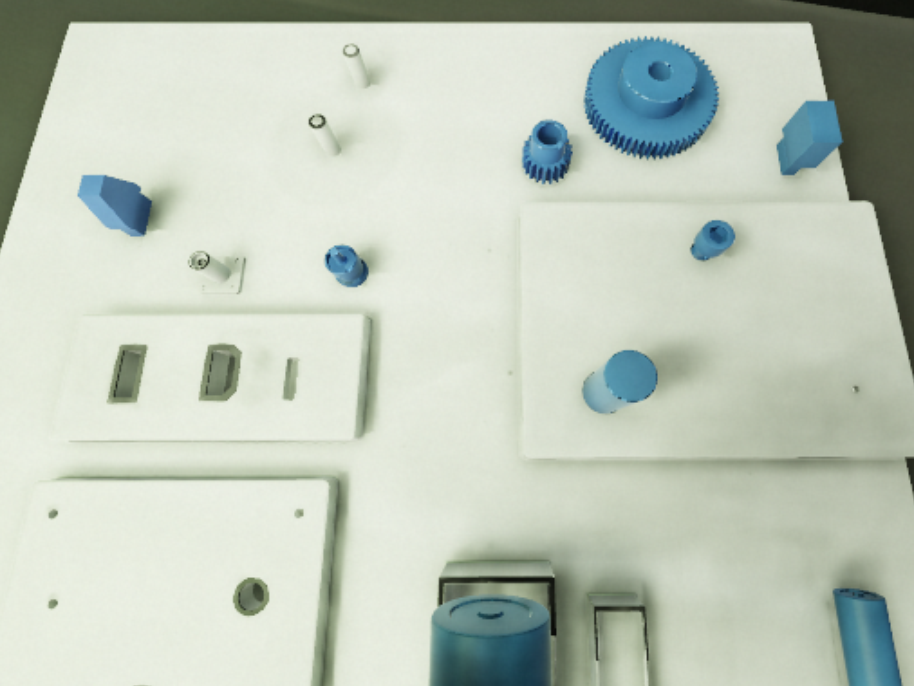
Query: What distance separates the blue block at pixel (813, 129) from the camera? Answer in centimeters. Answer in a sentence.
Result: Along the camera's viewing axis, the blue block at pixel (813, 129) is 18.6 cm out.
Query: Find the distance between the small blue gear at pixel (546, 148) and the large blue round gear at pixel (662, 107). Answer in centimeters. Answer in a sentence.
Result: The distance from the small blue gear at pixel (546, 148) to the large blue round gear at pixel (662, 107) is 5.8 cm.
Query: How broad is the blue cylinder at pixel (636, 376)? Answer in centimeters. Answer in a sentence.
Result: In reality, the blue cylinder at pixel (636, 376) is 1.6 cm wide.
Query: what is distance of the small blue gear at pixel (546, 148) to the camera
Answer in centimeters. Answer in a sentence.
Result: The depth of the small blue gear at pixel (546, 148) is 18.9 cm.
